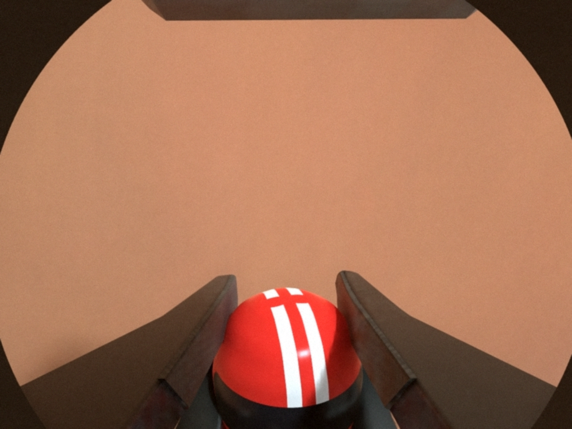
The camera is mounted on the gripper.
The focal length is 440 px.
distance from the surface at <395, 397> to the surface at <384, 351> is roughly 7 millimeters
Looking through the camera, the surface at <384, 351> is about 65 millimeters away.
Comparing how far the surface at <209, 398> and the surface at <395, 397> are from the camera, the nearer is the surface at <395, 397>.
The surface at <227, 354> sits 88 millimeters from the camera.
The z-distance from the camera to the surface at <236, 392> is 85 millimeters.
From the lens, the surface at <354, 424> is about 91 millimeters away.
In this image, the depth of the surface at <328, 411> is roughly 83 millimeters.
